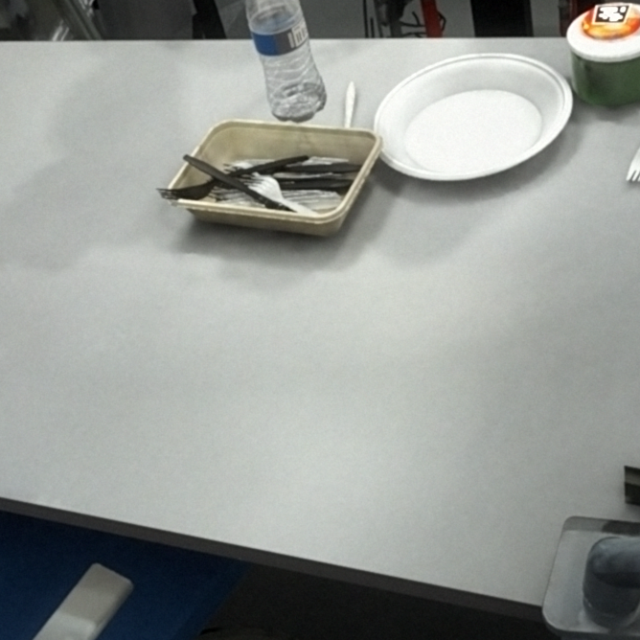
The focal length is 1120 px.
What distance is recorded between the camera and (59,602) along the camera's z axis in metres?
1.30

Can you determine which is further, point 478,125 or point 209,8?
point 209,8

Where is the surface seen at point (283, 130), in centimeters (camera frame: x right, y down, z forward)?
(-4.3, -21.8, 129.3)

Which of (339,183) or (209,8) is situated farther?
(209,8)

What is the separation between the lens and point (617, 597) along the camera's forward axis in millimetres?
782

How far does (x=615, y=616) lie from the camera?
2.639 feet

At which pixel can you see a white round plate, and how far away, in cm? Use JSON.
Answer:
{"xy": [489, 136], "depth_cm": 126.9}

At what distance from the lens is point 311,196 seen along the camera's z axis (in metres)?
1.25

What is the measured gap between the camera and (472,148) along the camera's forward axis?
1260mm

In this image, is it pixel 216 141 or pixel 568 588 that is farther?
pixel 216 141

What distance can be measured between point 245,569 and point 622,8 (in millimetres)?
768

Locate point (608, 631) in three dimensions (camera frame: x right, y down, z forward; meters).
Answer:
(0.209, 0.226, 0.821)

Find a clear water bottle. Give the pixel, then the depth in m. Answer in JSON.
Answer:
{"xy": [286, 62], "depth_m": 1.278}

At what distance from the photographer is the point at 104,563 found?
133.0cm

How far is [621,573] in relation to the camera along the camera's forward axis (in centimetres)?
75.6

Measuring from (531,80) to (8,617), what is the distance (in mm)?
873

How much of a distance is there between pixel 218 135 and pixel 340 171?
0.17m

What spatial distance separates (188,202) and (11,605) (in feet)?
1.72

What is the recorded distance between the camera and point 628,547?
0.76 m
